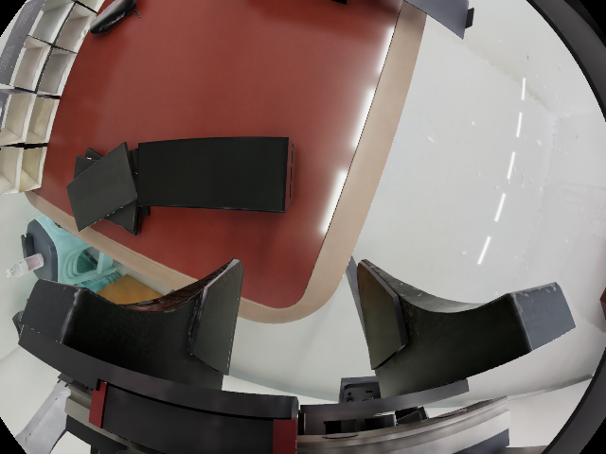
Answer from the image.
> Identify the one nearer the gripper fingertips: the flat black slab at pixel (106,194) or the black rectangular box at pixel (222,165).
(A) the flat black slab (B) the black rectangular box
(B) the black rectangular box
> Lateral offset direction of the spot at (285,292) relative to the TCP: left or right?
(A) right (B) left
(B) left
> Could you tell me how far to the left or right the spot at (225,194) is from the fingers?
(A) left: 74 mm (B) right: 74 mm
(A) left: 74 mm
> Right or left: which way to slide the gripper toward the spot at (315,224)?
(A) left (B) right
(B) right
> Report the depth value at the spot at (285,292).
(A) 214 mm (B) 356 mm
(B) 356 mm
